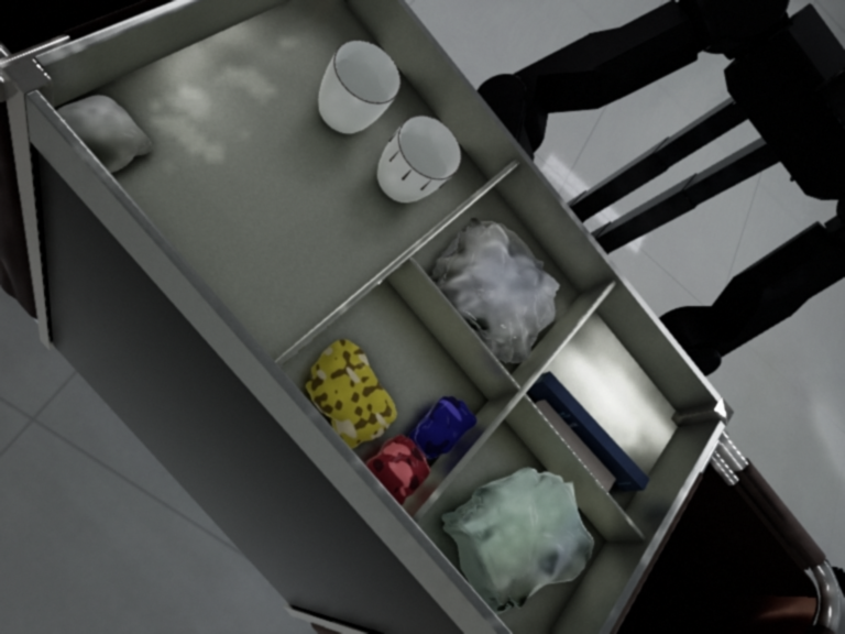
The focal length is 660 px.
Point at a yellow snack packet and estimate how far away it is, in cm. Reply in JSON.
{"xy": [338, 375], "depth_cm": 65.4}
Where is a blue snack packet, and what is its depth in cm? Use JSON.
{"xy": [457, 421], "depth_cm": 69.4}
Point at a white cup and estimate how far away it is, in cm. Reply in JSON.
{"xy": [363, 84], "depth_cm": 77.6}
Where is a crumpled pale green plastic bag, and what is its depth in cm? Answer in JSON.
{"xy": [530, 521], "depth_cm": 68.1}
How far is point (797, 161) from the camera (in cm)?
100.2
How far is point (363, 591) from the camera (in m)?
0.877
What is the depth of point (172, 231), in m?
0.647
